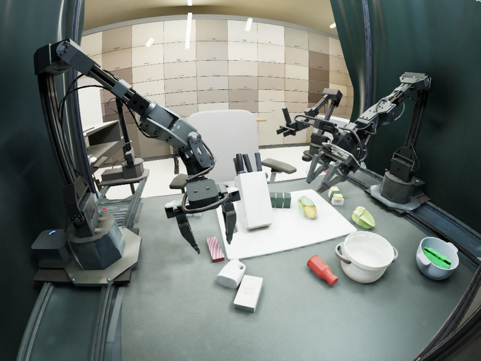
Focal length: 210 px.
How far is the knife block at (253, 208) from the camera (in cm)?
52.3
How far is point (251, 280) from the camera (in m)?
0.351
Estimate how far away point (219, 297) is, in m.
0.336
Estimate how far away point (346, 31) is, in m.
0.837
